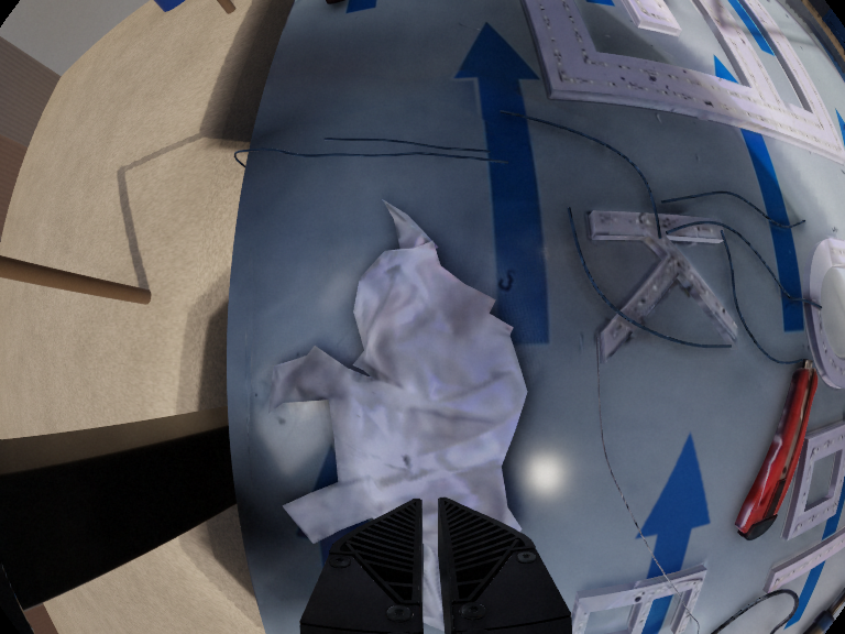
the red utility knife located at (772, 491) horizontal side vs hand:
Right
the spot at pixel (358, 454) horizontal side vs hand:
Left
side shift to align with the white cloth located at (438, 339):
Right by 0.5 cm
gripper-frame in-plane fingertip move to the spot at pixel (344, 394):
Left by 5.0 cm; up by 4.3 cm
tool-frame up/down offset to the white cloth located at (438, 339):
Up by 7.5 cm
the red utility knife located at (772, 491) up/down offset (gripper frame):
Down by 4.7 cm
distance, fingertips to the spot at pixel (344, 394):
10.7 cm
